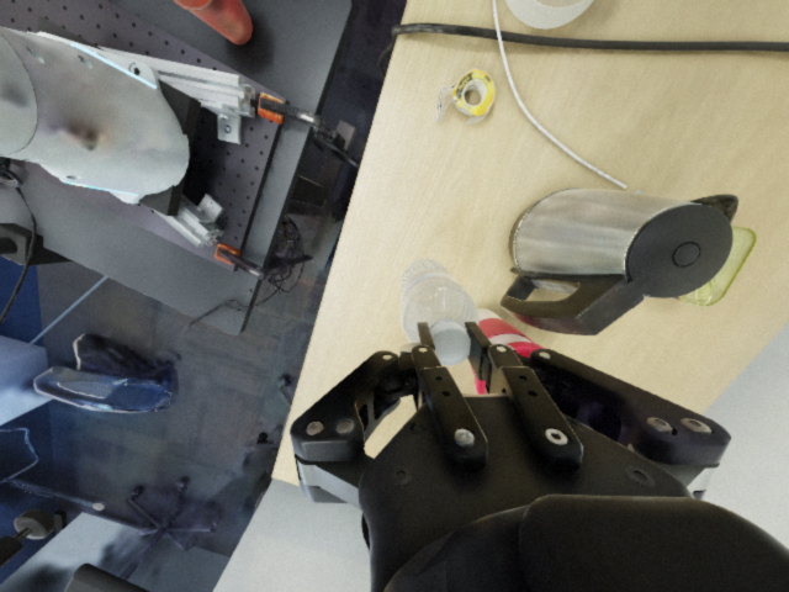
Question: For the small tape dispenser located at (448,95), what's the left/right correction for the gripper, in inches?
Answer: 1.1 to the right

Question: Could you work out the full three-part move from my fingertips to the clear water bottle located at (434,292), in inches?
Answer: 0.2 to the left / 1.0 up / 0.8 forward

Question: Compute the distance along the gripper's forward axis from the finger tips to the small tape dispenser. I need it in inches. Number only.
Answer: 8.9

